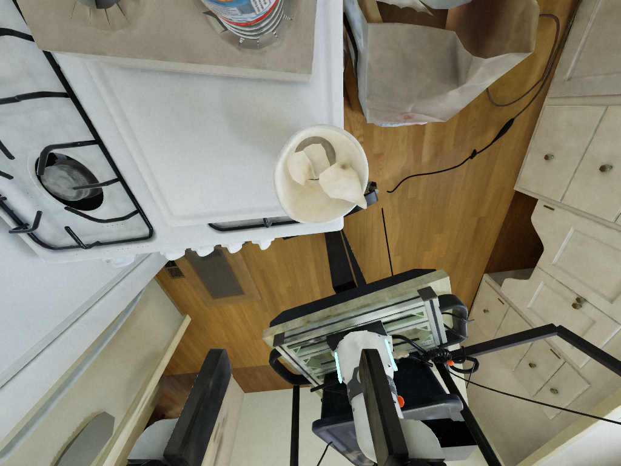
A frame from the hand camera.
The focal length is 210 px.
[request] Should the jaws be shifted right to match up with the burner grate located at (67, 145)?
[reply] No.
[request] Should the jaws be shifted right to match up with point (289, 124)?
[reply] No.
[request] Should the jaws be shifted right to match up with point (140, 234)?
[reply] No.
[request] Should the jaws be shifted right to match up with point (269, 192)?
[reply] No.
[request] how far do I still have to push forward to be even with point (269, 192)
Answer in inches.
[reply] 9.1 in.
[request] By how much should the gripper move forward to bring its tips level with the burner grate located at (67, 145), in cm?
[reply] 23.8 cm.
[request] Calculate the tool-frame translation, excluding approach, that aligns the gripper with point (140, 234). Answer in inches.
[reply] 12.7 in to the left and 3.5 in down.
